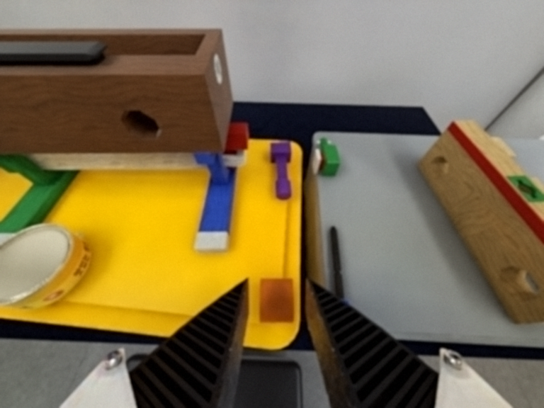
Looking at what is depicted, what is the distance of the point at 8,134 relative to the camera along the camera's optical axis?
0.549ft

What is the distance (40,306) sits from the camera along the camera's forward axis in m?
0.186

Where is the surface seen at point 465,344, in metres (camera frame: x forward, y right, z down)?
(0.272, 0.258, 0.187)

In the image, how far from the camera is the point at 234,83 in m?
0.615

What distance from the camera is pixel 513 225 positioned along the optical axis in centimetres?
18.2

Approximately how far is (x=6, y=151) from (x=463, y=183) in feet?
1.481

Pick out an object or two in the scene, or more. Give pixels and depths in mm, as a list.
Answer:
- orange block [280, 292]: 168 mm
- purple toy [281, 151]: 279 mm
- round can [51, 253]: 190 mm
- green block [333, 161]: 259 mm
- blue trestle [222, 216]: 229 mm

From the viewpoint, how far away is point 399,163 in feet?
0.973

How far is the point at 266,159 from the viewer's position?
0.991 feet

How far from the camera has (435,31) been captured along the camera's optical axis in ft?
1.676

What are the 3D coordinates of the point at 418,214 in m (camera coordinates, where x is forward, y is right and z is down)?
(0.248, 0.178, 0.013)

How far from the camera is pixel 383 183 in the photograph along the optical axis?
0.904 ft

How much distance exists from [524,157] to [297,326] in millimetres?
413

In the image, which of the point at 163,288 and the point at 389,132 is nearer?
the point at 163,288

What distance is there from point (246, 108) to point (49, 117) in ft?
1.612

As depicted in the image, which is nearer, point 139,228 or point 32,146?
point 32,146

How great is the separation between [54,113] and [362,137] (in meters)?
0.357

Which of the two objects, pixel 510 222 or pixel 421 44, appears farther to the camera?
pixel 421 44
